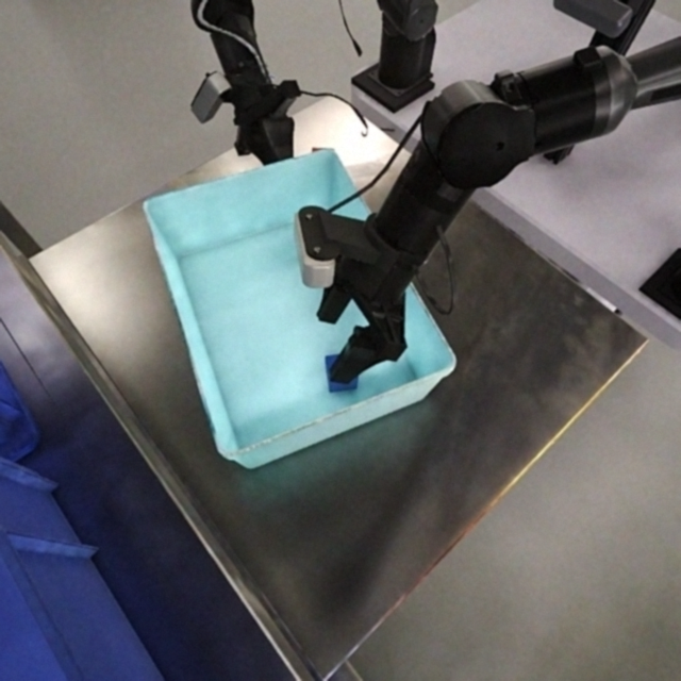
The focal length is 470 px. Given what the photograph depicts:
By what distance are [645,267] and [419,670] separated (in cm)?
100.7

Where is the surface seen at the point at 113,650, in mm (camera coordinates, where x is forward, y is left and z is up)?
(304, 147, -201)

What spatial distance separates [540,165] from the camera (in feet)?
2.54

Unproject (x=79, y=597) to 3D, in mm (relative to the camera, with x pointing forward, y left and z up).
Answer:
(313, 174, -171)

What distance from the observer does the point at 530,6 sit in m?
0.98

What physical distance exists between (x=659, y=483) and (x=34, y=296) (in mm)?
1517

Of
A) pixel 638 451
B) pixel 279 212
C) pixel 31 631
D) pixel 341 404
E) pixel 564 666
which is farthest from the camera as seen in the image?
pixel 638 451

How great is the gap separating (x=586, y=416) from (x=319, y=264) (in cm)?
131.0

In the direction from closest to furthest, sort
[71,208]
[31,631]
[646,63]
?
[31,631]
[646,63]
[71,208]

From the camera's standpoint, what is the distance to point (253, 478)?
1.674 feet

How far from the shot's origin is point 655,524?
1.25 meters

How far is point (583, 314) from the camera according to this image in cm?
61.3

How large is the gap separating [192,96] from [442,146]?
204.5cm

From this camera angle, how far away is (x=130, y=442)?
1.379ft

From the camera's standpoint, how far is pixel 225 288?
0.61 meters

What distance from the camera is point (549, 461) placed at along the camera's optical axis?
1.33m

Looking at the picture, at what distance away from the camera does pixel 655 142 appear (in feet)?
2.64

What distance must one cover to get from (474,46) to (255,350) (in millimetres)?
773

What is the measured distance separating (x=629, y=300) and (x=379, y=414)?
0.42 metres

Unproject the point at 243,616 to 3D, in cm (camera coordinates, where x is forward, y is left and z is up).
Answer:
(36.1, 7.5, -21.2)

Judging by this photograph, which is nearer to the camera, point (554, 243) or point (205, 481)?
point (205, 481)

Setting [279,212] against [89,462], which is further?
[279,212]

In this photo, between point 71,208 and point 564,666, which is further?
point 71,208
